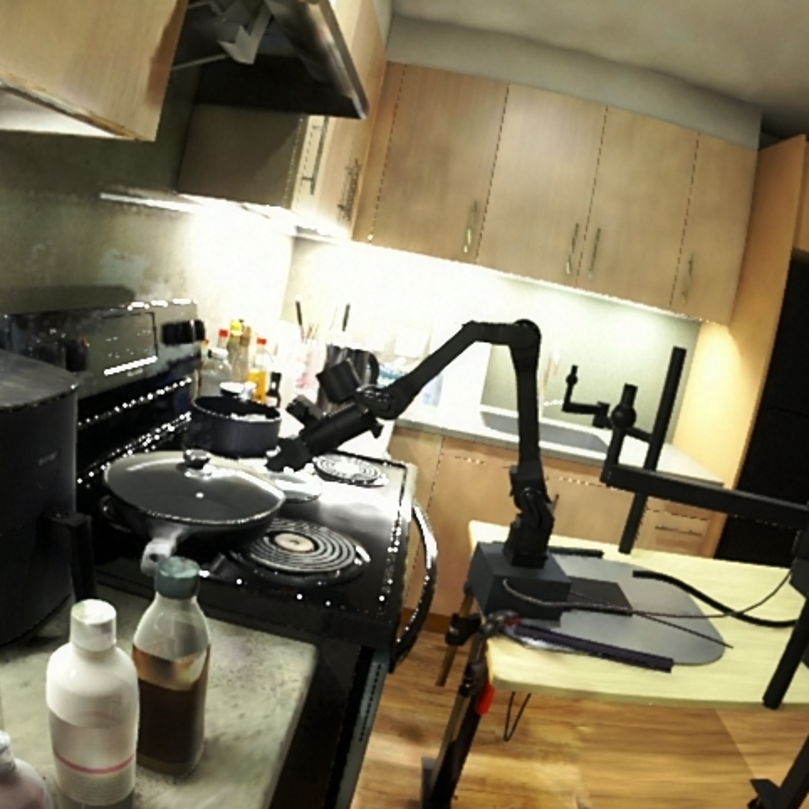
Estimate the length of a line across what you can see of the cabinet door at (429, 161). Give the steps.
Physical span: about 41.7 cm
Endpoints: (387, 153), (491, 174)
Span in pixels = sqrt((491 - 387)^2 + (174 - 153)^2) = 106 px
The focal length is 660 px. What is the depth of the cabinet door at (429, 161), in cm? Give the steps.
Distance from the camera = focal length * physical span / span in pixels = 660 * 41.7 / 106 = 259.6 cm
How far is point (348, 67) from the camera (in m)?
1.043
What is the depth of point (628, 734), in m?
1.948
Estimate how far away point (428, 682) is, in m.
2.153
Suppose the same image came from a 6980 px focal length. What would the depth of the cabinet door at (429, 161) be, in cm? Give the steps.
Distance from the camera = focal length * physical span / span in pixels = 6980 * 41.7 / 106 = 2745.9 cm
